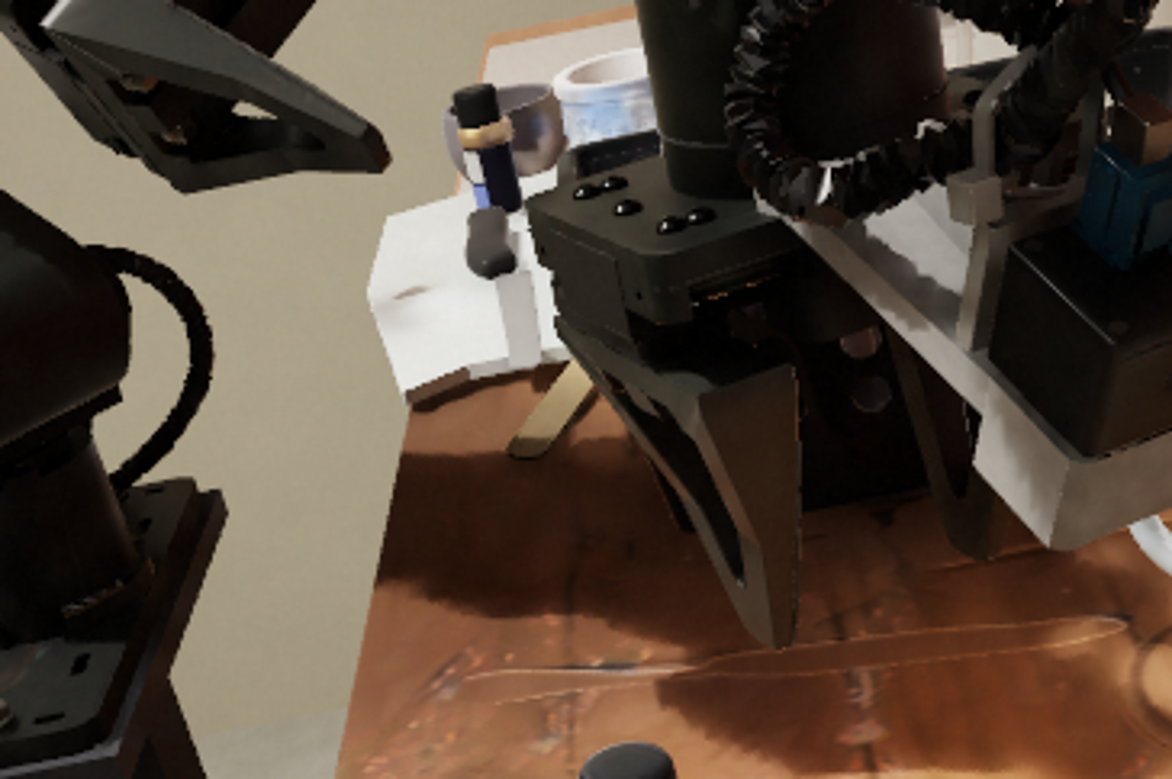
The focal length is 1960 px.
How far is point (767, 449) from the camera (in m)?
0.374
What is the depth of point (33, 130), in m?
2.008
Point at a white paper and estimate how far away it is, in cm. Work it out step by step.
Pixel: (445, 320)
Endpoints: (374, 318), (495, 280)
Apparent size = √((495 - 374)² + (318 - 280)²) = 127 px
Actual size ≈ 6.4 cm
Depth = focal length · actual size / apparent size = 1960 · 6.4 / 127 = 98.8 cm
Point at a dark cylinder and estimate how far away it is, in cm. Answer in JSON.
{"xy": [494, 178], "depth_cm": 105.9}
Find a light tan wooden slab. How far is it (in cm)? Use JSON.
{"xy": [536, 426], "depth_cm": 81.8}
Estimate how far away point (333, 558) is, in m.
2.253
